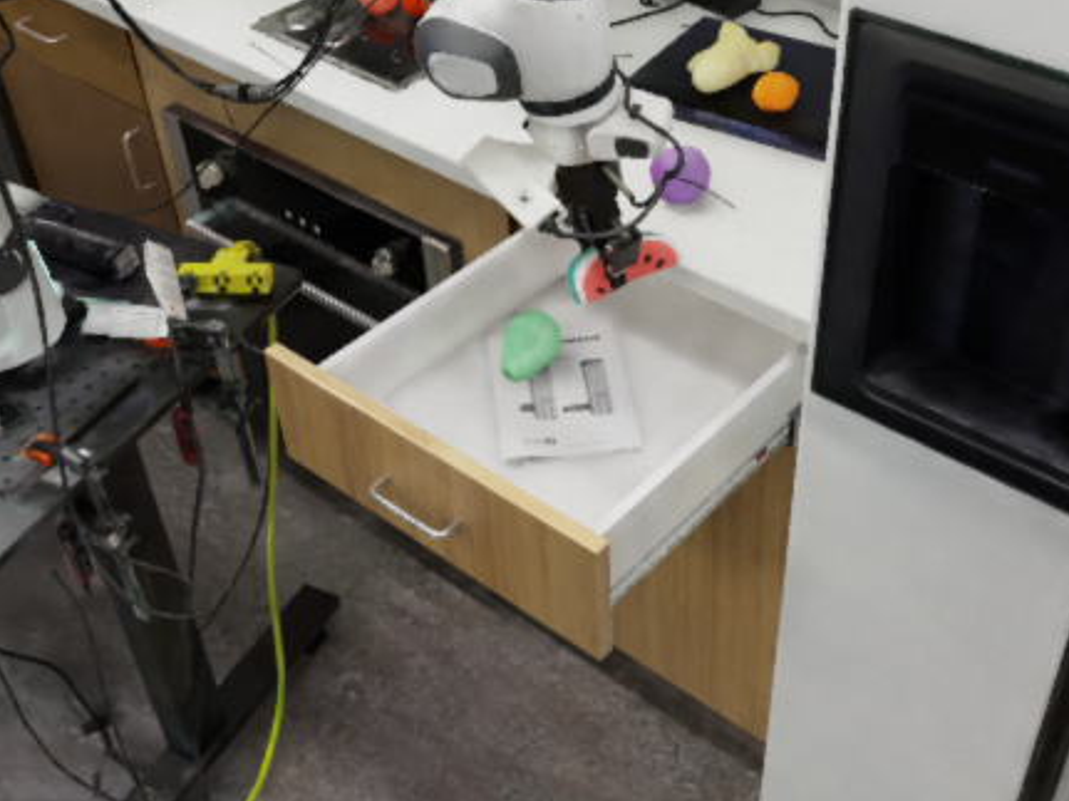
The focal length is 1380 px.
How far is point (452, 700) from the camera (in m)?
2.11
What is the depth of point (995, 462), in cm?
110.3
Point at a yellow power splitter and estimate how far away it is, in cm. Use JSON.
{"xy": [239, 276], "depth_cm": 163.8}
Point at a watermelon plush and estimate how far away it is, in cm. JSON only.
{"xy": [584, 266], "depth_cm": 138.5}
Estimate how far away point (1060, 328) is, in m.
1.07
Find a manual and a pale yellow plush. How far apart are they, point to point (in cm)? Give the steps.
Manual: at (571, 405), depth ≈ 153.6 cm
Pale yellow plush: at (730, 53), depth ≈ 166.6 cm
Difference across the image ≈ 46.3 cm
Depth difference = 166.6 - 153.6 = 13.0 cm
Total distance = sqrt(difference across the image^2 + depth difference^2) = sqrt(46.3^2 + 13.0^2) = 48.1 cm
